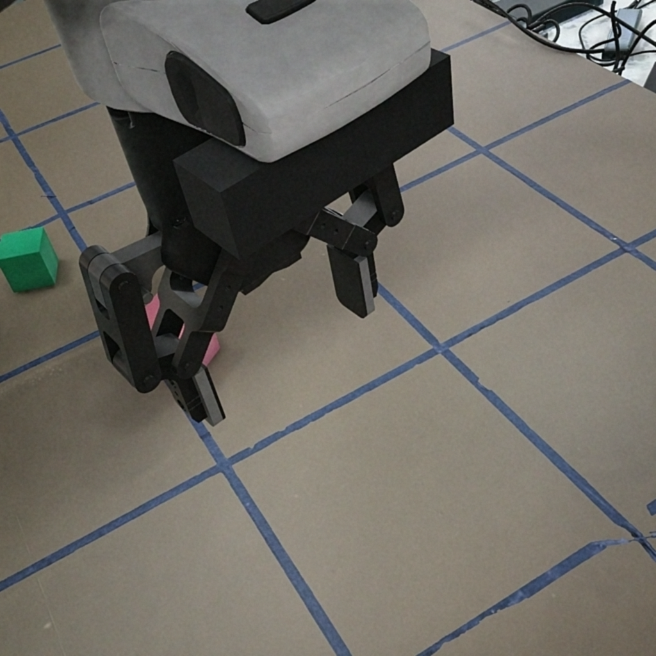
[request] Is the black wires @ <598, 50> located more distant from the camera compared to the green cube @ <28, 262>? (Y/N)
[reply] Y
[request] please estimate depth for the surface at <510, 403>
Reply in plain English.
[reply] 773 millimetres or so.
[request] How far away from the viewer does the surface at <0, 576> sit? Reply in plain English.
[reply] It's about 716 millimetres away.
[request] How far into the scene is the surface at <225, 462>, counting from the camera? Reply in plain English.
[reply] I'd estimate 769 millimetres.
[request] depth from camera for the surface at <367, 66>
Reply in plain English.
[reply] I'd estimate 233 millimetres.
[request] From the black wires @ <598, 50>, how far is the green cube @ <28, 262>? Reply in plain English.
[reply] Approximately 811 millimetres.
